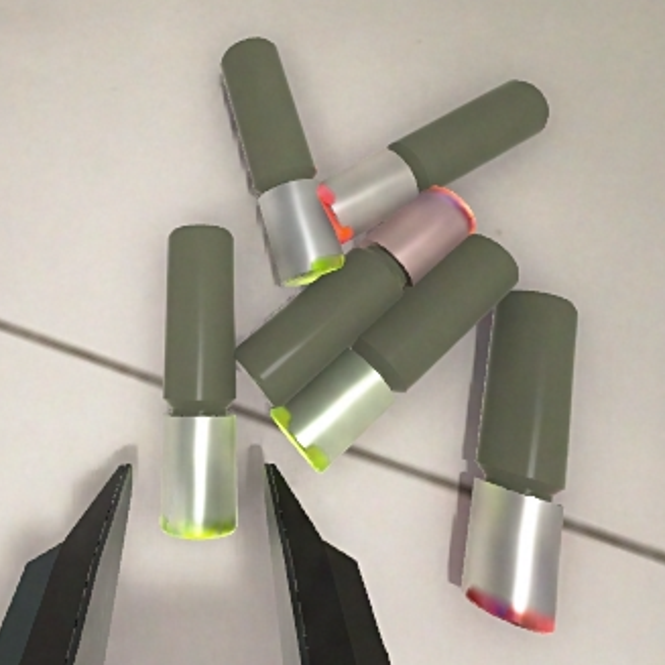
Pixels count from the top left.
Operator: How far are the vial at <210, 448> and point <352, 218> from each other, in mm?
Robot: 72 millimeters
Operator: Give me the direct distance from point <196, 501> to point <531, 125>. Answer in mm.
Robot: 143 millimeters
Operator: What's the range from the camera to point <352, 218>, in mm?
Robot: 145 millimeters
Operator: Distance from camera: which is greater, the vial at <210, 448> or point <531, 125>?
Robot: point <531, 125>
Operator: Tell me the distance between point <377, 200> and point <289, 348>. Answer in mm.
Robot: 49 millimeters
